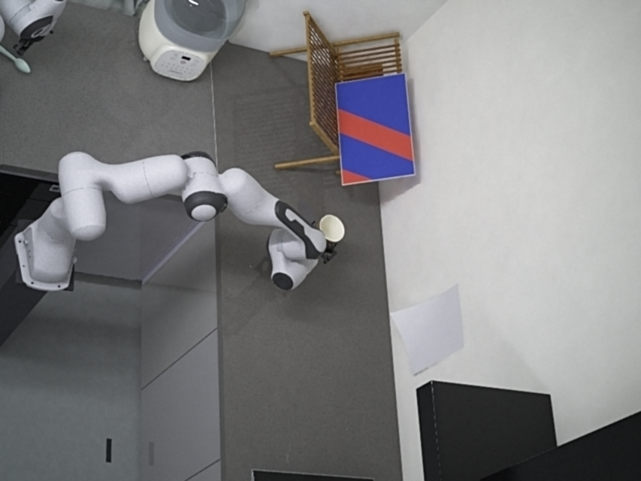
> Where along the depth axis is point column 409, row 220, counting from the camera?
4.29m.
> What is the distance between the camera and point column 249, row 145?
4.31m.
> the camera and the dish rack at column 367, row 68 more than 2m apart? (Y/N)
Y.
> Is the camera more than 5m away from the cooker at column 193, row 63? (Y/N)
N.
> Estimate how far the dish rack at column 367, row 68 lies from the board at column 382, row 153 in the physical scene.
0.46m.
> Which one is closer to the lens, point column 573, row 249 or the steamer at column 209, row 43, in this image?
Point column 573, row 249.
